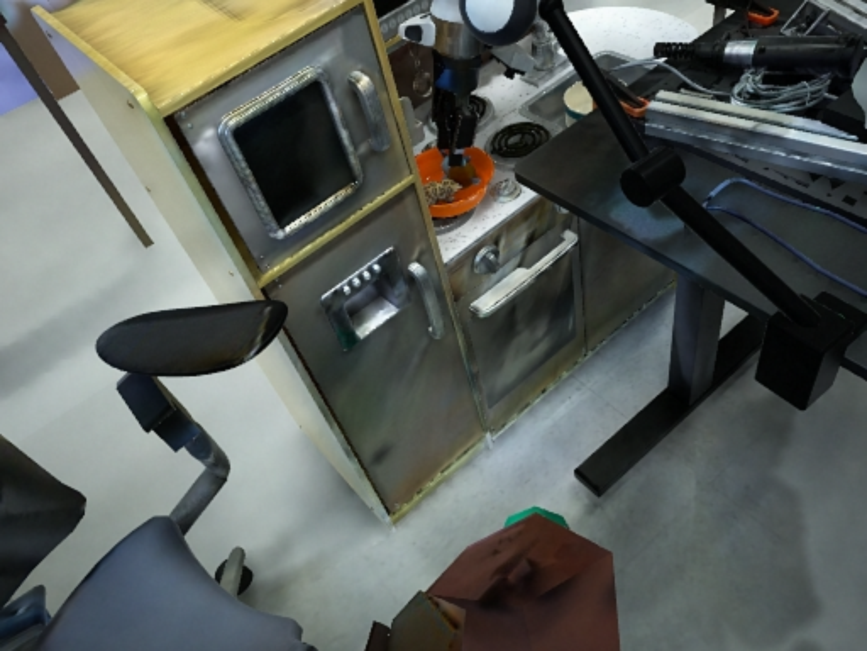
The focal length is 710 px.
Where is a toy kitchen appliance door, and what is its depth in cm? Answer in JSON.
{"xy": [265, 134], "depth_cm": 80.3}
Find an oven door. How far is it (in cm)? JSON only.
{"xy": [512, 331], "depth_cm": 135.9}
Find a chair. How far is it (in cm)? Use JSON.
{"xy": [141, 607], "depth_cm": 91.1}
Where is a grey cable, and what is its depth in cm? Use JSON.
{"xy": [825, 80], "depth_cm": 84.3}
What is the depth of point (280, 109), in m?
0.800
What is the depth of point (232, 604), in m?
0.892
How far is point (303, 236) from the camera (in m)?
0.916
